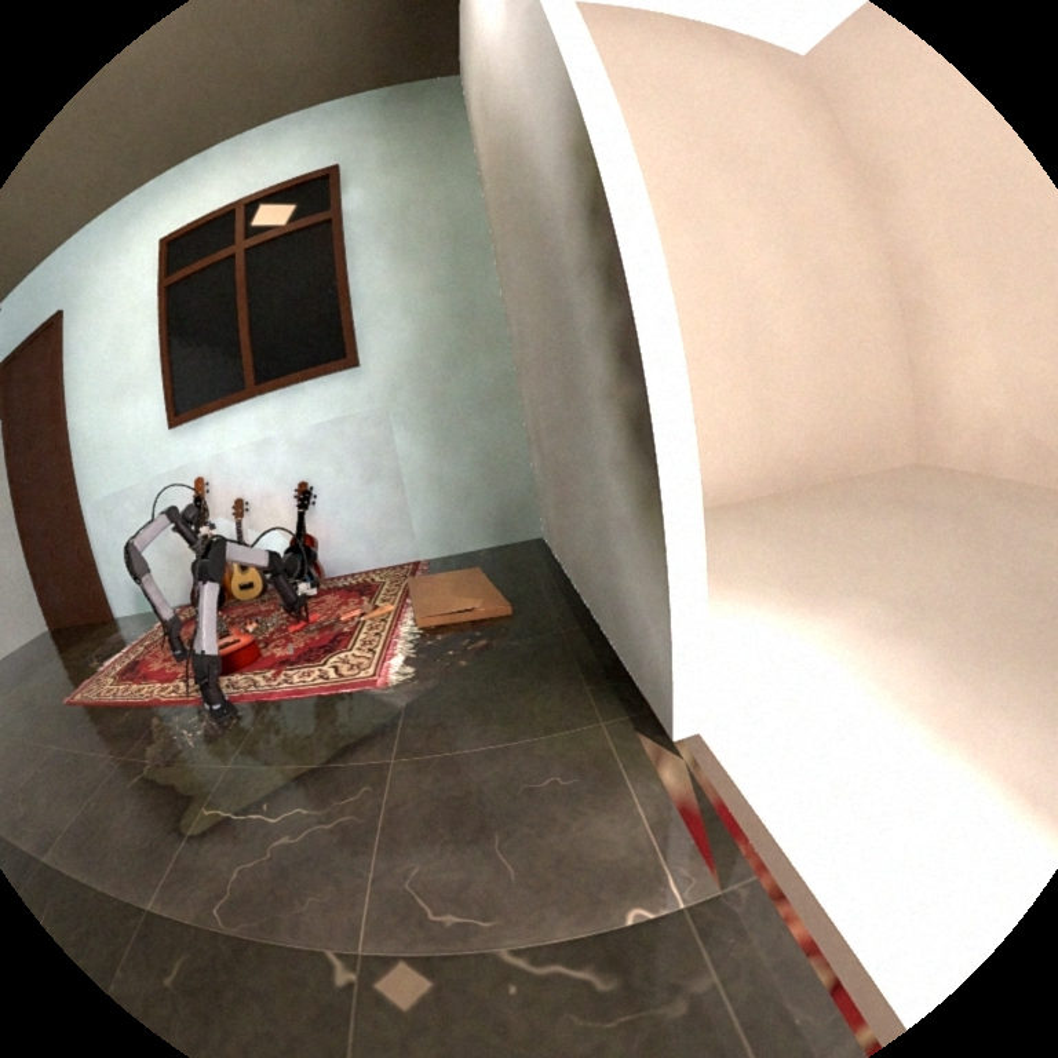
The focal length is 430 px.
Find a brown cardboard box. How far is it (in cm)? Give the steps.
Pixel: (470, 598)
Opposite edges: (410, 602), (497, 590)
Span in pixels = sqrt((497 - 410)^2 + (602 - 590)^2) = 88 px
True span: about 29.8 cm
Depth = focal length * true span / span in pixels = 430 * 29.8 / 88 = 145.6 cm
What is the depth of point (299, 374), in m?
1.740
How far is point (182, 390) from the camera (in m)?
1.674
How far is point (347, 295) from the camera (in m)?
1.689
